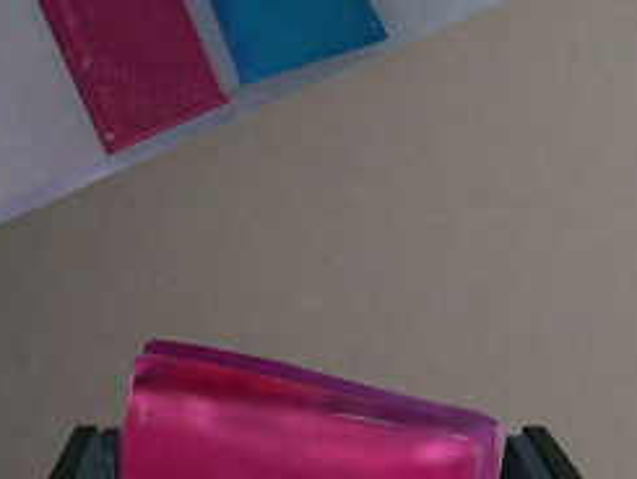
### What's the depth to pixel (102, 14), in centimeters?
15.7 centimeters

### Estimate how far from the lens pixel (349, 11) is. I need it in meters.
0.160 meters

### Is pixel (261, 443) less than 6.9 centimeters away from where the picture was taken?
no

